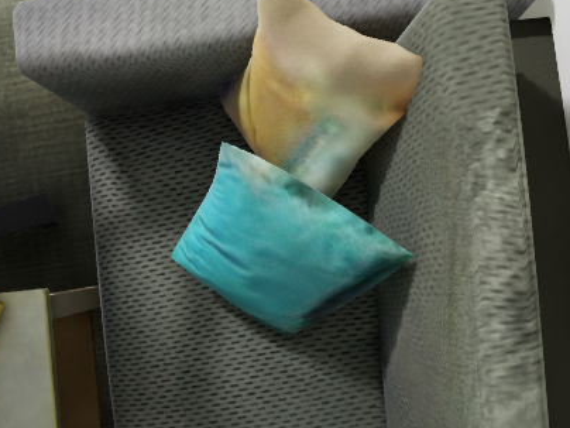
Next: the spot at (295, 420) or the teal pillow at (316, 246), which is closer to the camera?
The teal pillow at (316, 246)

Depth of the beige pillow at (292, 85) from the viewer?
~801 mm

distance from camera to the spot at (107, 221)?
~1033 mm

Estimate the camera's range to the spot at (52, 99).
~1487 mm

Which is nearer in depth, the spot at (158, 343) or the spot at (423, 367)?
The spot at (423, 367)

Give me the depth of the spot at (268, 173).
~743 mm

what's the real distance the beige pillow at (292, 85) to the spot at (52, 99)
~937 mm

